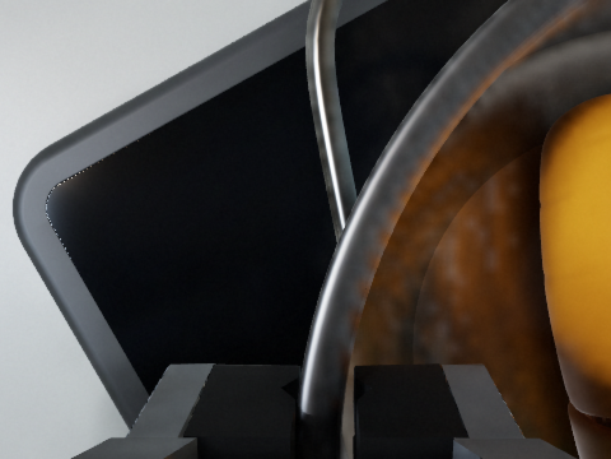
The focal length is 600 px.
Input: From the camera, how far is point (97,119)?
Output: Approx. 11.5 cm
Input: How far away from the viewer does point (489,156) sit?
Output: Approx. 10.6 cm
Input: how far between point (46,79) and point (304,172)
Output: Approx. 5.3 cm
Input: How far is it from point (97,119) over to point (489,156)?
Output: Approx. 7.3 cm
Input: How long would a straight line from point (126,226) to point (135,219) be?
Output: Approx. 0.2 cm
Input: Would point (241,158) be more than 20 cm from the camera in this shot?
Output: No
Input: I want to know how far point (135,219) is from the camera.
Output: Approx. 11.4 cm
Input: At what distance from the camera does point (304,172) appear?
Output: Approx. 11.2 cm
